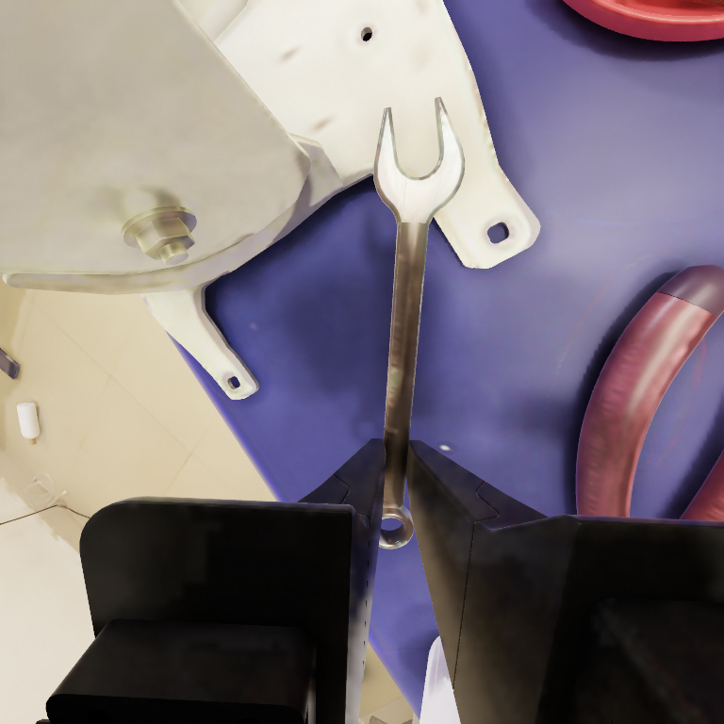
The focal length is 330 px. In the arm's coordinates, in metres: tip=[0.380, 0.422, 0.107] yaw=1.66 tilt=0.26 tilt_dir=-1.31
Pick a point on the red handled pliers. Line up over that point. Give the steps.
Red handled pliers: pixel (646, 345)
Going straight down, the gripper lands at: (411, 401)
Error right in the picture ≈ 0.077 m
Error up in the picture ≈ 0.037 m
Picture right, in the arm's axes = (cos(yaw), sin(yaw)) = (cos(1.66), sin(1.66)) = (-0.089, 0.996)
Picture up, in the arm's axes = (-sin(yaw), cos(yaw)) = (-0.996, -0.089)
Move = error right × picture right + error up × picture up = 0.077 × (-0.089, 0.996) + 0.037 × (-0.996, -0.089) = (-0.044, 0.073) m
Goal = tip + move = (0.380, 0.422) + (-0.044, 0.073) = (0.336, 0.495) m
Distance to move = √((-0.044)² + 0.073²) = 0.085 m
Lined up before the move (within 0.02 m)? 0.085 ≥ 0.02, so no
